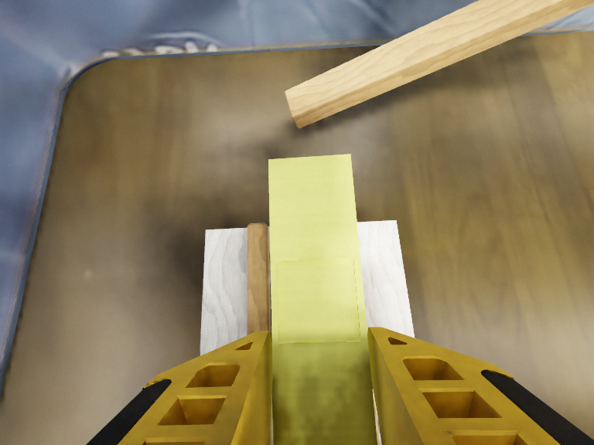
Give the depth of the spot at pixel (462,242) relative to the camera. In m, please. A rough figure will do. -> 0.19 m.
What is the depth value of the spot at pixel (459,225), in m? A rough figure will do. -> 0.19 m.
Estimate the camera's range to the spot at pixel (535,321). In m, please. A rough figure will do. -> 0.18 m.
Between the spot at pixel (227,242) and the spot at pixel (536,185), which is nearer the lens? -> The spot at pixel (227,242).
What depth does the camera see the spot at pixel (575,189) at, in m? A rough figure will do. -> 0.20 m.
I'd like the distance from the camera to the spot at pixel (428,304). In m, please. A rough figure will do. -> 0.18 m.
